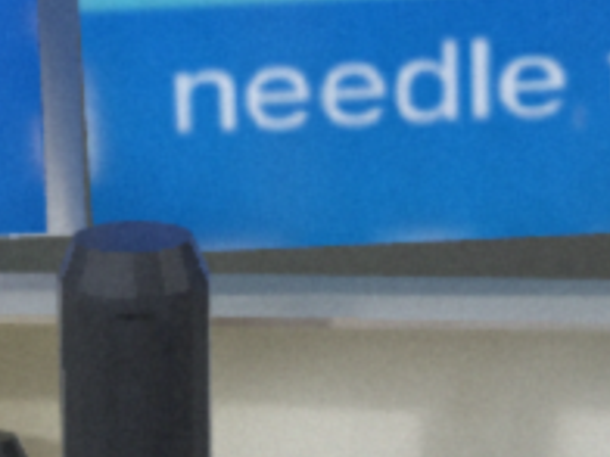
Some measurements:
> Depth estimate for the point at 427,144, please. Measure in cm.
9.8 centimeters
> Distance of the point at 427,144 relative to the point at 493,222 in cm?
0.8 centimeters
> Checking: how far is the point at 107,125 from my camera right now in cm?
9.5 centimeters
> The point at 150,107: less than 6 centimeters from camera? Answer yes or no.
no
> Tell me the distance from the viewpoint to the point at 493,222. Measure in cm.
9.8 centimeters
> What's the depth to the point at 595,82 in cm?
9.9 centimeters
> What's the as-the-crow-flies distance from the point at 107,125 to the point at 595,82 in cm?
3.7 centimeters
